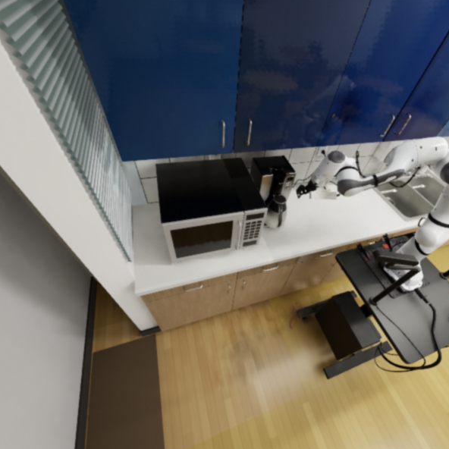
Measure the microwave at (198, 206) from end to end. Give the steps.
Physical span ≈ 50.6 cm
Edge pixels: (160, 214), (260, 194)
Span in pixels = √((260 - 160)² + (214 - 194)²) = 102 px
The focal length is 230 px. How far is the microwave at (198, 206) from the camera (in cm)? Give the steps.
Depth = focal length · physical span / span in pixels = 230 · 50.6 / 102 = 114.1 cm
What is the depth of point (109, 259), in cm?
97.6
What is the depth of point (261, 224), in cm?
121.4
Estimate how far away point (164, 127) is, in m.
0.811
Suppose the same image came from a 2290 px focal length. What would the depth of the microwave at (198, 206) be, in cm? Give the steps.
Depth = focal length · physical span / span in pixels = 2290 · 50.6 / 102 = 1136.0 cm
